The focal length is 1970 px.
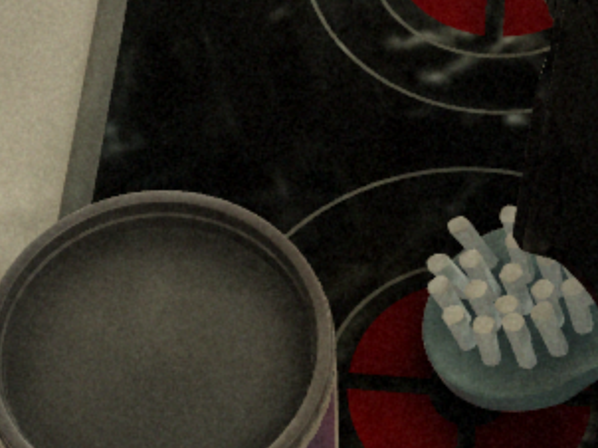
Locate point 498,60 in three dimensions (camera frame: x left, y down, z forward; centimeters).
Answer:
(-4.5, -3.7, 44.7)

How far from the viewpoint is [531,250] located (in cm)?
34.3

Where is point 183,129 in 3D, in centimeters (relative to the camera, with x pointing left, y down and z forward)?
(2.6, -2.1, 44.0)

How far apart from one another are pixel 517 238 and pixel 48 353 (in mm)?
87

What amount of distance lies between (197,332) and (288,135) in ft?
0.297

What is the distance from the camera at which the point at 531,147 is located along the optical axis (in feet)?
1.043

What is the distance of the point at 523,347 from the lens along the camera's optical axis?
386 mm

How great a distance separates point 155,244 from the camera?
368 mm

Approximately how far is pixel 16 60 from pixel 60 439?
0.134 meters

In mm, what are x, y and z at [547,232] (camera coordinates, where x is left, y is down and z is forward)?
(-42, 2, 336)

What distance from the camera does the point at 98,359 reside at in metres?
0.357

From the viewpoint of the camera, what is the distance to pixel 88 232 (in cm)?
36.6

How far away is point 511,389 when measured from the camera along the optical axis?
0.389m

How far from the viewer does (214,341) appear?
1.174 ft

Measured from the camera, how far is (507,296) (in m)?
0.387
